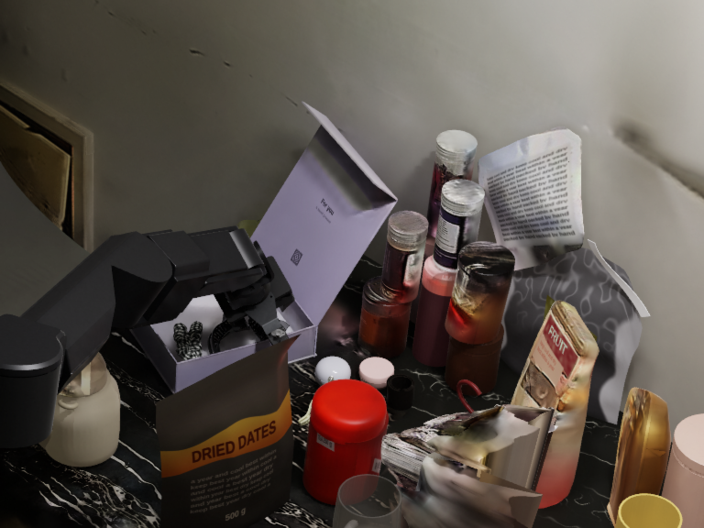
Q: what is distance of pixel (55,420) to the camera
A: ~3.06 m
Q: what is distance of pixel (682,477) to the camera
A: ~3.05 m
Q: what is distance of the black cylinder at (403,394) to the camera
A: ~3.23 m
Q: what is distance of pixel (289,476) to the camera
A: ~3.05 m
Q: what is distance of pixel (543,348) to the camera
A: ~3.08 m
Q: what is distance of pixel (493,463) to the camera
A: ~2.95 m
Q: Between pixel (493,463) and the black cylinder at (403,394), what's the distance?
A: ~0.31 m
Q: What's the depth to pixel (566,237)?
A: ~3.13 m
